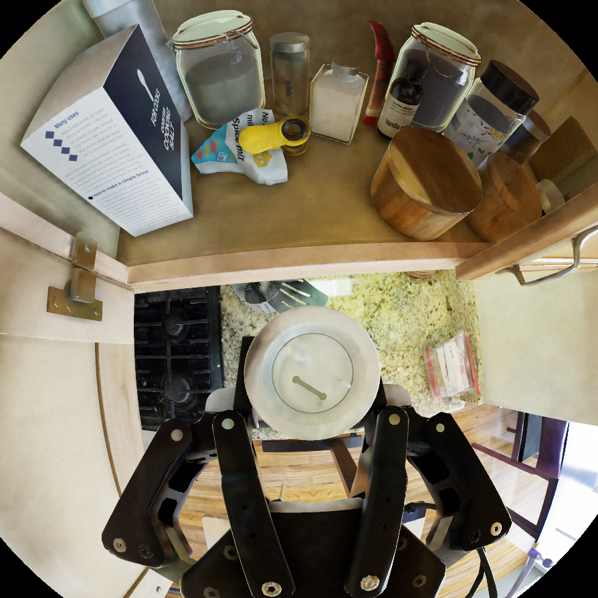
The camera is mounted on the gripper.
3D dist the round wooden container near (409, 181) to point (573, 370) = 0.541 m.
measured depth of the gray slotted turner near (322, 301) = 0.523 m.
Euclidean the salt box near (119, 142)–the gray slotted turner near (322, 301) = 0.450 m.
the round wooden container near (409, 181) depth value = 0.175 m.
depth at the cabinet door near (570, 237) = 0.104 m.
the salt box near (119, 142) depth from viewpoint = 0.117 m.
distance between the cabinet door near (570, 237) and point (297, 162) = 0.260 m.
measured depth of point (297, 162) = 0.251 m.
